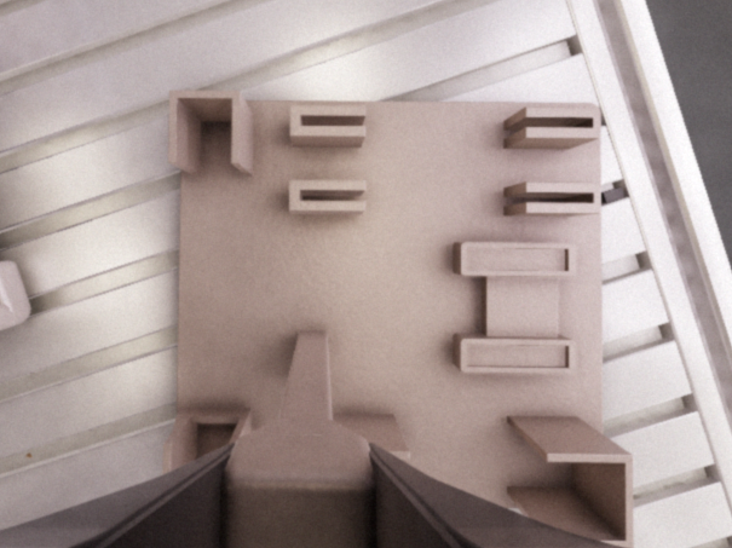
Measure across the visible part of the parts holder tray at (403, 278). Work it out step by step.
True span ≈ 21.7 cm
Edge pixels: (177, 357), (602, 357)
Span in pixels = 602 − 177 = 425 px
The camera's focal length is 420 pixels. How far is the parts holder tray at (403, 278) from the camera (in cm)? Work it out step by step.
Depth = focal length × true span ÷ span in pixels = 420 × 21.7 ÷ 425 = 21.4 cm
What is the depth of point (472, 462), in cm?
21.3
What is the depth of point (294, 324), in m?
0.216
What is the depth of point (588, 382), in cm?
21.4
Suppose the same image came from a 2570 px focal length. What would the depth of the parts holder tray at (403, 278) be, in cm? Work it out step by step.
Depth = focal length × true span ÷ span in pixels = 2570 × 21.7 ÷ 425 = 131.2 cm
